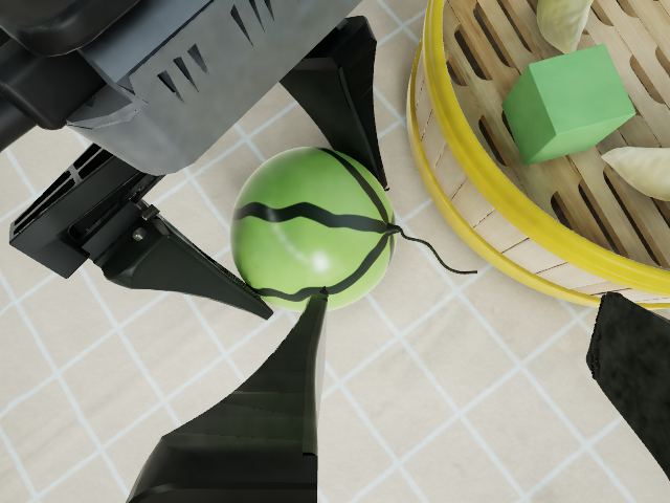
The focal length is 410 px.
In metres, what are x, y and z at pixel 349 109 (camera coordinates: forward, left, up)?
(0.159, -0.005, 0.055)

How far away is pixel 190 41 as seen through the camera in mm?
60

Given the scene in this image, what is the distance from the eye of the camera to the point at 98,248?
5.30 inches

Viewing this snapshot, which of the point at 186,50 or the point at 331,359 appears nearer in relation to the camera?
the point at 186,50

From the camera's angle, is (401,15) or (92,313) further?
(401,15)

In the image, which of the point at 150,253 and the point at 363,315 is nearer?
the point at 150,253

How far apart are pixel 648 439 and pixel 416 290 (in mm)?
122

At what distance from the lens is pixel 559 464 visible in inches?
7.85

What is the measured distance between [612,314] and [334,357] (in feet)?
0.429

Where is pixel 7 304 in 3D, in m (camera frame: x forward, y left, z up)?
(0.229, 0.182, -0.029)

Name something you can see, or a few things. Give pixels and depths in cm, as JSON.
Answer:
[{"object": "green striped watermelon ball", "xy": [304, 227], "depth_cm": 15.1}, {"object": "green cube block", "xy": [549, 115], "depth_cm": 17.1}]

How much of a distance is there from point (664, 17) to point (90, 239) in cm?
28.7

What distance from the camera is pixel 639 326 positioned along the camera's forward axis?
10.7cm

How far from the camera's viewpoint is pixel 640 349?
10.7cm

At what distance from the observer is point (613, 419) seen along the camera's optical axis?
0.201m

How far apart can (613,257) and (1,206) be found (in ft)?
1.022

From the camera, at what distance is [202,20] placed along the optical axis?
2.35 inches

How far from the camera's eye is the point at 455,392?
0.207 meters
